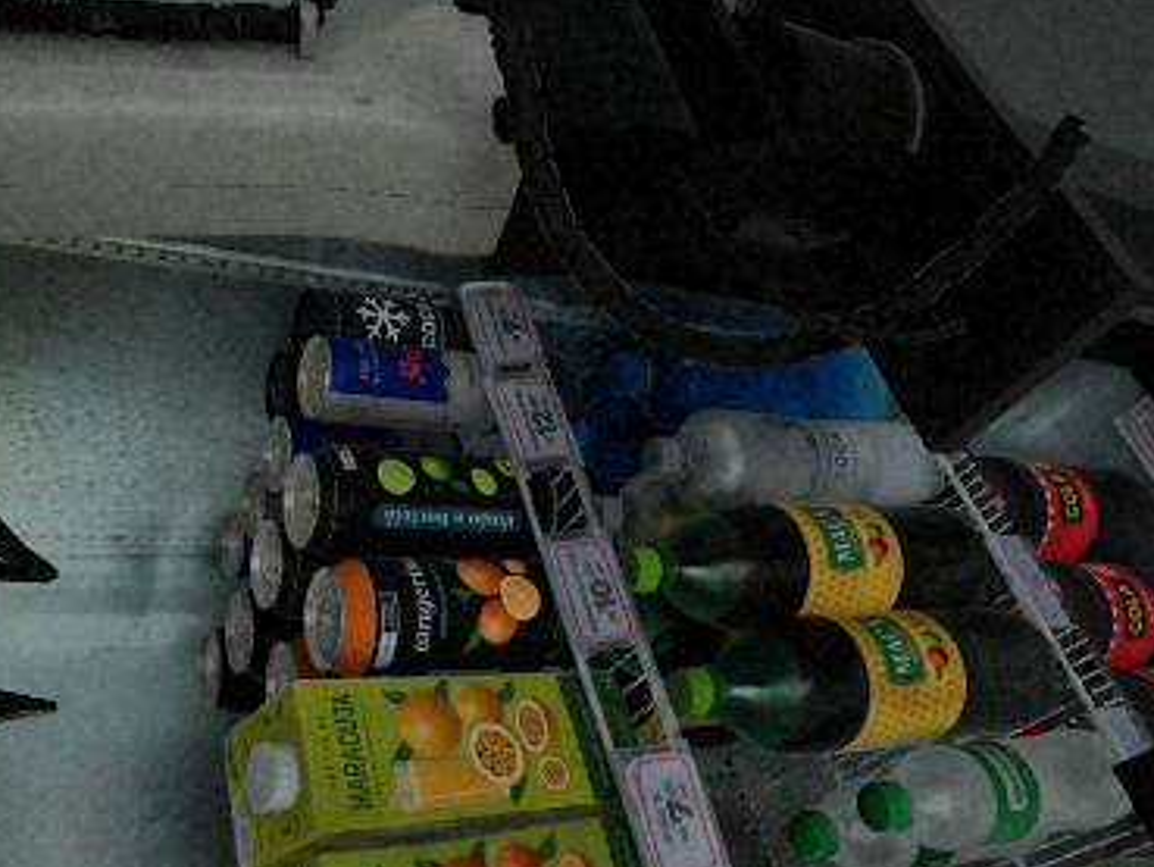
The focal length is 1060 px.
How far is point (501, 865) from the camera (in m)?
0.490
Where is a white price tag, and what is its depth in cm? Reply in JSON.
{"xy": [614, 615], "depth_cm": 57.6}
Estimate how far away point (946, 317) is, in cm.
31.7
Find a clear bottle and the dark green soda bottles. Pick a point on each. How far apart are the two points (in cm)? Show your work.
Clear bottle: pixel (1055, 771), depth ≈ 66.8 cm
Dark green soda bottles: pixel (952, 649), depth ≈ 69.2 cm
Difference in the image plane ≈ 9.1 cm
Depth difference = 69.2 − 66.8 = 2.4 cm
Distance = √(difference in the image plane² + depth difference²) = √(9.1² + 2.4²) = 9.4 cm
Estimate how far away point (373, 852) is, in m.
0.467
